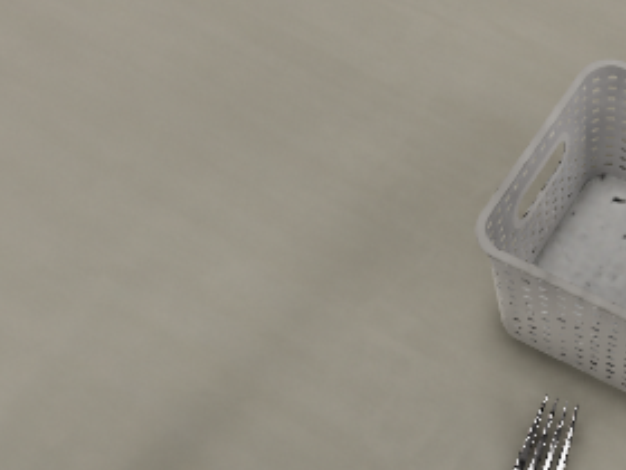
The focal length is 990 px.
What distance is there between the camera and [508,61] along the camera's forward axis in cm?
66.9

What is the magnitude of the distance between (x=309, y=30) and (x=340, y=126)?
0.299ft

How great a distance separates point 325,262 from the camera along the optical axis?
23.62 inches

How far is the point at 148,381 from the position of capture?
57.5cm

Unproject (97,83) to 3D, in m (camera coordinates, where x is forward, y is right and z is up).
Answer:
(0.713, -0.138, 0.099)

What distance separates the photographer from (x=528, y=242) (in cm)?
55.4

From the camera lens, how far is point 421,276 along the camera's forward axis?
583mm

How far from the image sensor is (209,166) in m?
0.656

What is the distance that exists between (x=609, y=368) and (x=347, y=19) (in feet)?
1.083

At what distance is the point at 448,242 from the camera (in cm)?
59.3

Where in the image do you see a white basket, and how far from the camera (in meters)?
[575, 278], 0.561 meters

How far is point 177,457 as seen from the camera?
21.45 inches

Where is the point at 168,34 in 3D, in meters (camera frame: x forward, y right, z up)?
(0.730, -0.095, 0.136)

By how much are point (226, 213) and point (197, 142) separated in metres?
0.062

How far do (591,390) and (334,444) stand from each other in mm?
142
